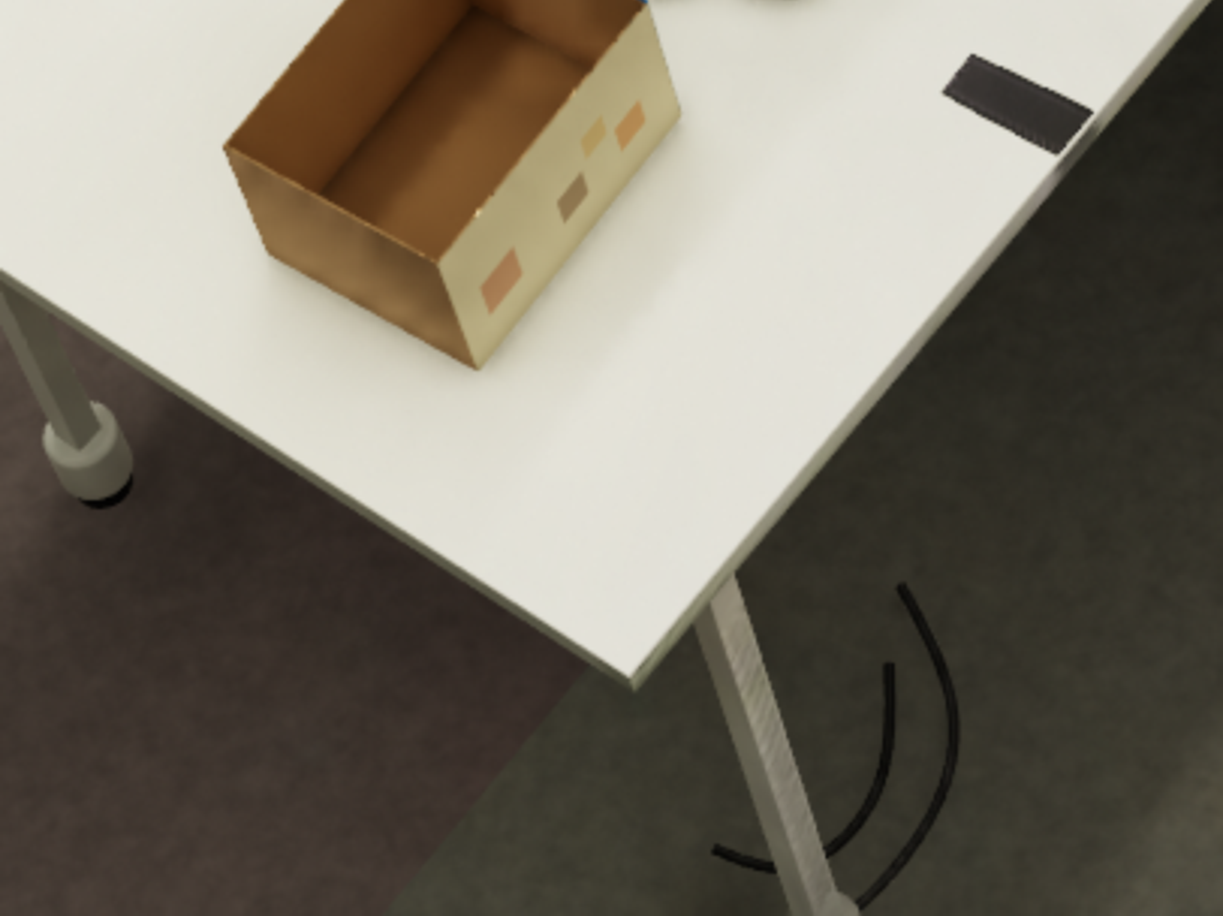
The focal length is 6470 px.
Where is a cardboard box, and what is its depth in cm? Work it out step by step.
Pixel: (471, 161)
Edges: (320, 27), (599, 216)
Apparent size = √((599 - 320)² + (216 - 27)²) = 337 px
True size ≈ 25.1 cm
Distance from the camera = focal length · true size / apparent size = 6470 · 25.1 / 337 = 481.9 cm
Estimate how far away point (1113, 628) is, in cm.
550.0
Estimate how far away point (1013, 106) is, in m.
4.864
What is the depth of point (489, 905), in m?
5.418
